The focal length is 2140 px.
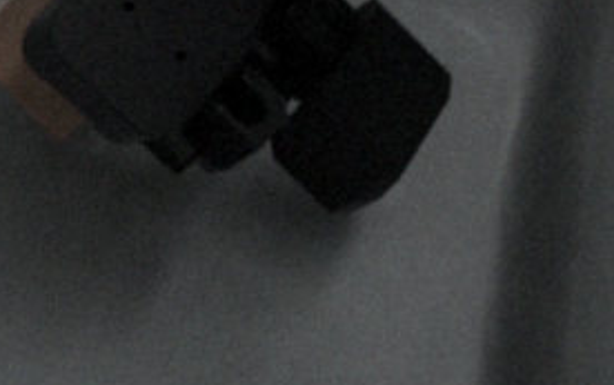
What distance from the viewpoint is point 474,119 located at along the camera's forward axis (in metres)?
0.76

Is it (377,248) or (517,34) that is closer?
(377,248)

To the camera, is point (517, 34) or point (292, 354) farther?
point (517, 34)

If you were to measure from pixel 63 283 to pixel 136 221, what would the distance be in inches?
1.49

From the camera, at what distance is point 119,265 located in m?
0.70

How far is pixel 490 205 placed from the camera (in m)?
0.73

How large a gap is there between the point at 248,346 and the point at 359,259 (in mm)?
54

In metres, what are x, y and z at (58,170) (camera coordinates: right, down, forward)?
(-0.085, -0.008, 0.739)

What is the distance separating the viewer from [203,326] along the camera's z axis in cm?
68.2

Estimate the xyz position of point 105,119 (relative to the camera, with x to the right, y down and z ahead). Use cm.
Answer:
(-5.6, -2.1, 60.2)

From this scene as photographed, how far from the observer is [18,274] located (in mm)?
698

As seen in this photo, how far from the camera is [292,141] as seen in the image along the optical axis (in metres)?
0.65

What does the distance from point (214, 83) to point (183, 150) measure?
2.1 centimetres

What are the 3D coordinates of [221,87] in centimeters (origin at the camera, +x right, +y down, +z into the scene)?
(-2.5, -3.0, 62.0)

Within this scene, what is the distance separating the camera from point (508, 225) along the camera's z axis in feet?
2.36

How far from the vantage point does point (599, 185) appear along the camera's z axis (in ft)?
2.20

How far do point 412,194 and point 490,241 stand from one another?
1.36 inches

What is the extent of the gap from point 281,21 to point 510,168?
0.16m

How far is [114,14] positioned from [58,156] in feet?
0.53

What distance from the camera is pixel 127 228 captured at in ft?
2.35
